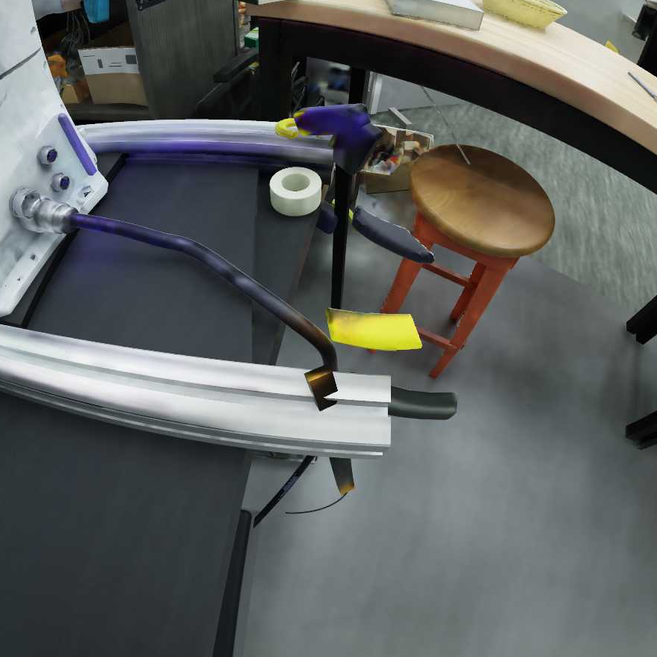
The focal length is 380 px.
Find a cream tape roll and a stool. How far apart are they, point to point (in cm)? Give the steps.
Cream tape roll: pixel (306, 199), depth ~ 29.2 cm
Stool: pixel (485, 200), depth ~ 70.4 cm
Offset in the image plane ~ 33.0 cm
Depth offset = 70.4 - 29.2 = 41.2 cm
Straight-line distance = sqrt(offset in the image plane**2 + depth offset**2) = sqrt(33.0**2 + 41.2**2) = 52.8 cm
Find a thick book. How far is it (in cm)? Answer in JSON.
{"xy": [463, 9], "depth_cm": 43.8}
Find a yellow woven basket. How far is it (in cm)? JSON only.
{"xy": [500, 4], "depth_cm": 55.3}
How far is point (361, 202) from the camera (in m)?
1.472
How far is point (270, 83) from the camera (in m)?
0.660
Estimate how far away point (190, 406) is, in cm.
17.6
